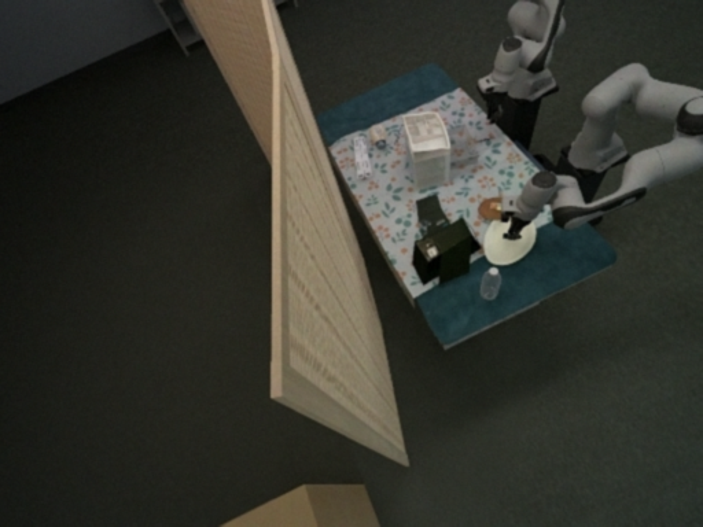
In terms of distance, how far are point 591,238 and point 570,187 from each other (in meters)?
0.390

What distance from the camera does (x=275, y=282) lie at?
58.9 centimetres

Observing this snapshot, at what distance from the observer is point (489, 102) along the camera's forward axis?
5.633ft

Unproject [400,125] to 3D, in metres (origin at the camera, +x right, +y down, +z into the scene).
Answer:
(0.245, -0.695, 2.041)

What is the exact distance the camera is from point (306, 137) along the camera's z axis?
3.286 ft

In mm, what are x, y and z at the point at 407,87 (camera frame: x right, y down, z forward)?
(297, -942, 2165)

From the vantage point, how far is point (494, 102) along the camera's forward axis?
168.1 centimetres

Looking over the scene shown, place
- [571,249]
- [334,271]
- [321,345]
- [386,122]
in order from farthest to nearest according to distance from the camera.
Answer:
1. [386,122]
2. [571,249]
3. [334,271]
4. [321,345]

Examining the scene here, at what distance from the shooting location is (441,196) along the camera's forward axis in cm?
178.8

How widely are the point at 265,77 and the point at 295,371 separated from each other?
52.76 inches

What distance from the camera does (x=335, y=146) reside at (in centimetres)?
206.1

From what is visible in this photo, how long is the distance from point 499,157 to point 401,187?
0.457 metres

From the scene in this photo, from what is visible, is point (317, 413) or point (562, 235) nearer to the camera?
point (317, 413)

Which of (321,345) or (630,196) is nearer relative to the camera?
(321,345)

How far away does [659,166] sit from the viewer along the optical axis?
1173mm

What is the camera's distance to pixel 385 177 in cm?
190.1

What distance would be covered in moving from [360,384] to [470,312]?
2.009ft
